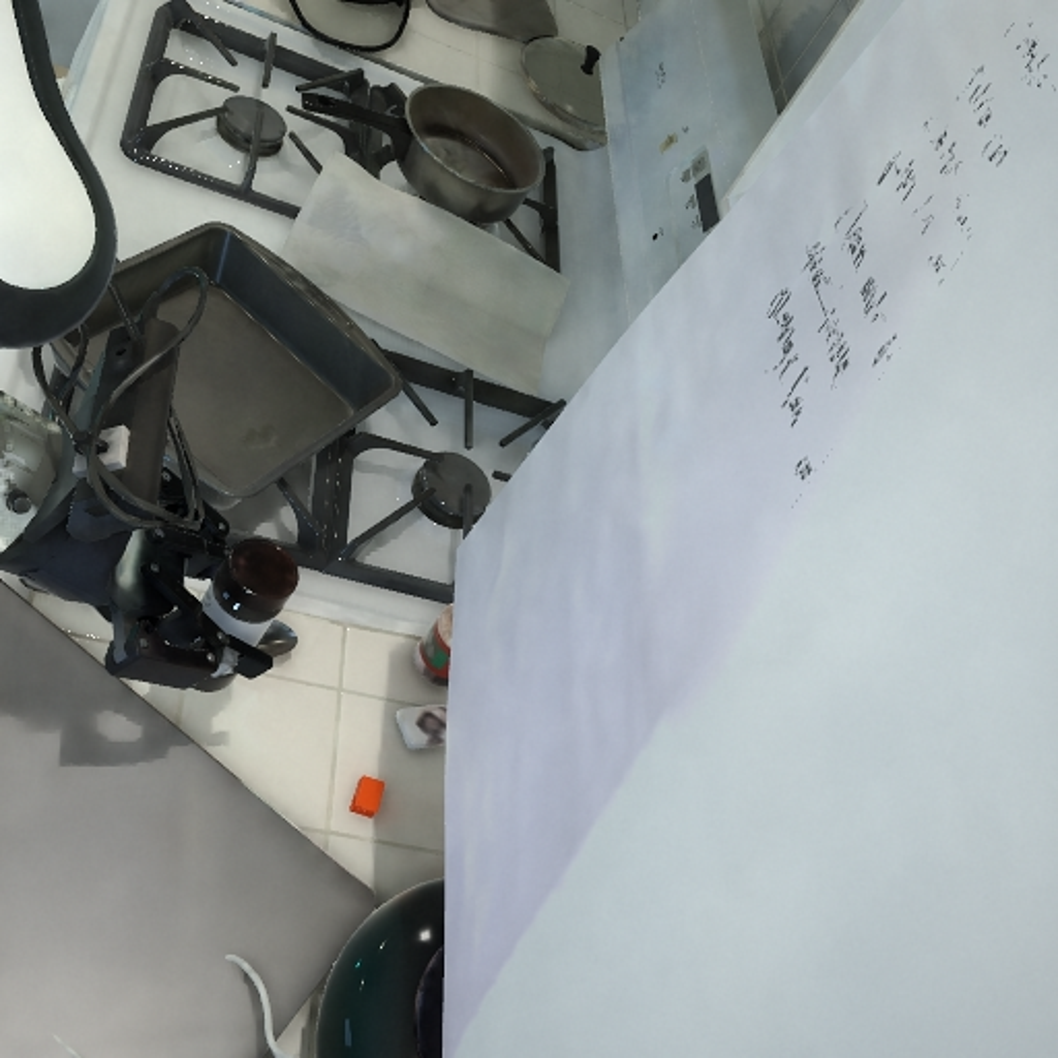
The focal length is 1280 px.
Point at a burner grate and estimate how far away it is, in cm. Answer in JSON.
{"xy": [267, 52], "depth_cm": 133.0}
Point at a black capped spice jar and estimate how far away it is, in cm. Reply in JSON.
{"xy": [249, 620], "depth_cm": 74.5}
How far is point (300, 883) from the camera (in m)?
0.825
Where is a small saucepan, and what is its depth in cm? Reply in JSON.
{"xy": [451, 172], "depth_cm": 126.2}
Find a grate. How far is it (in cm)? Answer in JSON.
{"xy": [346, 561], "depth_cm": 101.1}
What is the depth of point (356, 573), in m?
1.015
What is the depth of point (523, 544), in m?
0.708
